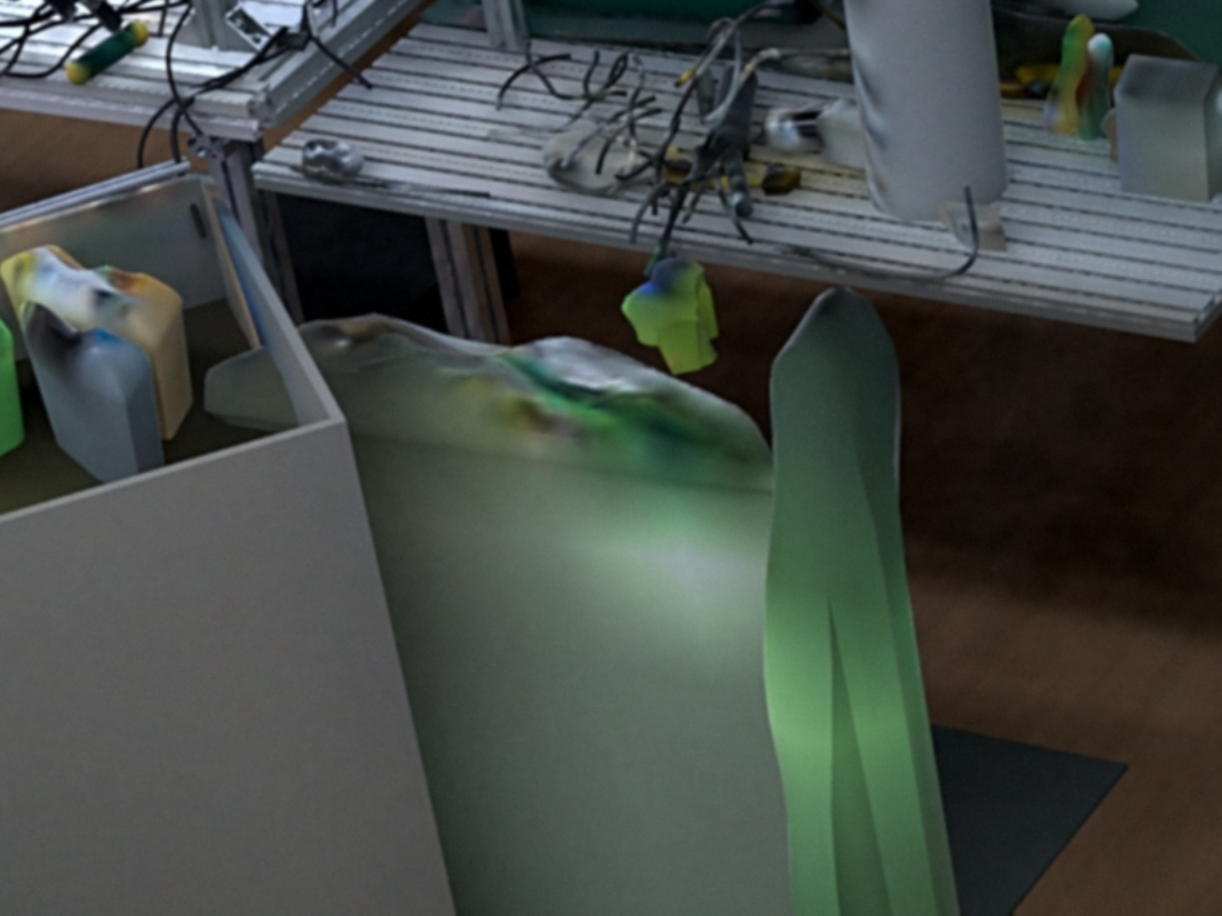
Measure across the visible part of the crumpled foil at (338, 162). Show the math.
Actual size ≈ 5.5 cm
Opposite edges: (302, 158), (363, 166)
Size in the image = sqrt((363 - 302)^2 + (166 - 158)^2) = 62 px
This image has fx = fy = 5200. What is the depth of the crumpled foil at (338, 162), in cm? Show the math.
Distance from the camera = focal length * actual size / size in the image = 5200 * 5.5 / 62 = 461.3 cm
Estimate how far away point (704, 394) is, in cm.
435.9
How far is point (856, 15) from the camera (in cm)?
427.5
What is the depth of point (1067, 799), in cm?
478.5
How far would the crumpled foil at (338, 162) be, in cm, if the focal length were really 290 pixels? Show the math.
Distance from the camera = focal length * actual size / size in the image = 290 * 5.5 / 62 = 25.7 cm
